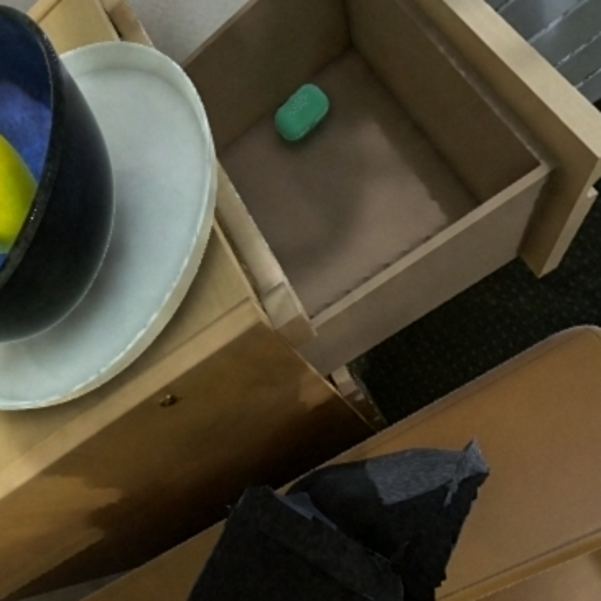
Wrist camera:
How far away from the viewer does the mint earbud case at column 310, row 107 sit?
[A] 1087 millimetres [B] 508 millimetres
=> B
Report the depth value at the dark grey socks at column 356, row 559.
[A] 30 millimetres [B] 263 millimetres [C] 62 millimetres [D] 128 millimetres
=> C
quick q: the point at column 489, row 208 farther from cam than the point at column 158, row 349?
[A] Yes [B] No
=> A
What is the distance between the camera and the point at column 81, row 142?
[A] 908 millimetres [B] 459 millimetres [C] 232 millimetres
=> C
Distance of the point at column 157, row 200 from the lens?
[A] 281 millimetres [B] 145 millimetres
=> A
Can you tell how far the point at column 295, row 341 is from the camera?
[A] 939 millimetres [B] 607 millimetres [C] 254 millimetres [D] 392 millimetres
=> C
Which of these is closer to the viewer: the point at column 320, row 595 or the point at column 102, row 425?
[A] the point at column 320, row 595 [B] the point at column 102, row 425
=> A
